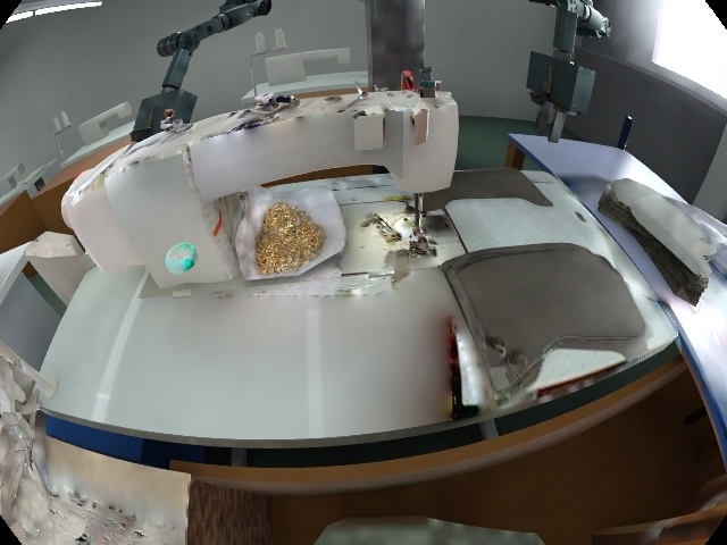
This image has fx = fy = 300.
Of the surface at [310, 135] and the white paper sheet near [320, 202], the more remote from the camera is the white paper sheet near [320, 202].
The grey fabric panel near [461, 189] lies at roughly 56.4 cm from the camera.
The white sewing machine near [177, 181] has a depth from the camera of 29.8 cm.
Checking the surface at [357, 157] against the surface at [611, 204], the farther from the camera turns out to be the surface at [611, 204].
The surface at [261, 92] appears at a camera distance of 163.2 cm.
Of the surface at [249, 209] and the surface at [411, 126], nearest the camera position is the surface at [411, 126].
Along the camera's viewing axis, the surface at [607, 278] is 37.8 cm out.
